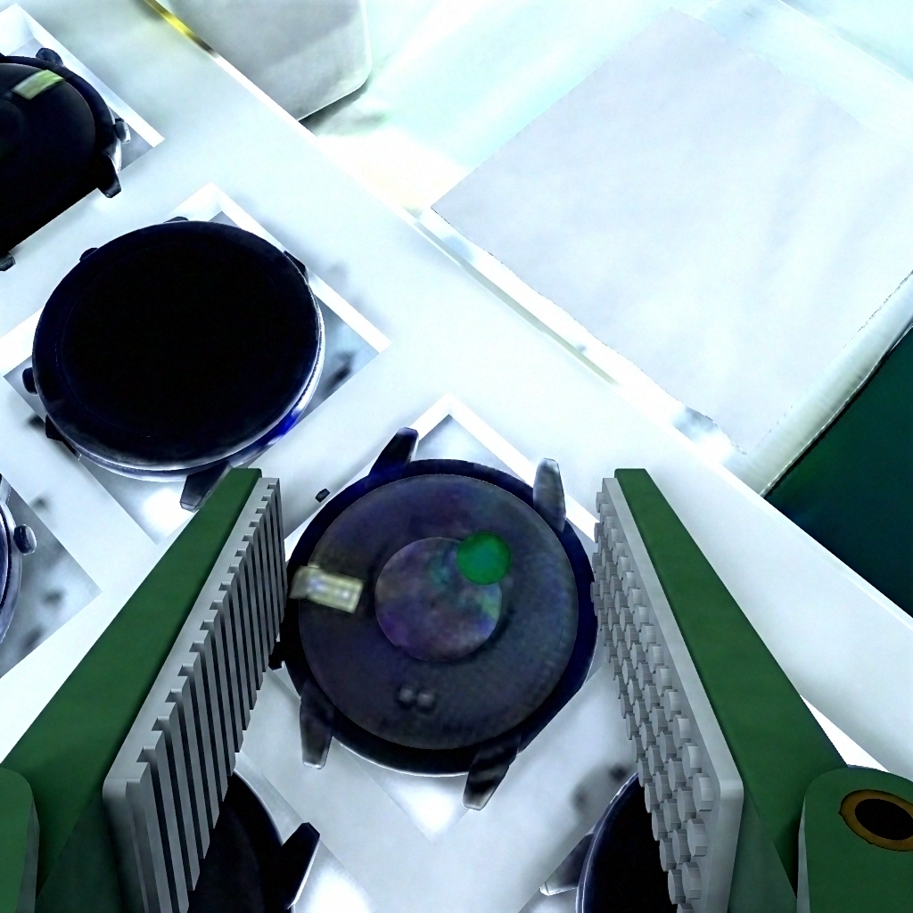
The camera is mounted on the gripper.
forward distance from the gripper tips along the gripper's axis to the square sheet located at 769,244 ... 103 millimetres
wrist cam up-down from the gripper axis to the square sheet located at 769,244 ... 30 millimetres up
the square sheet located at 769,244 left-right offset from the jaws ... 81 millimetres right
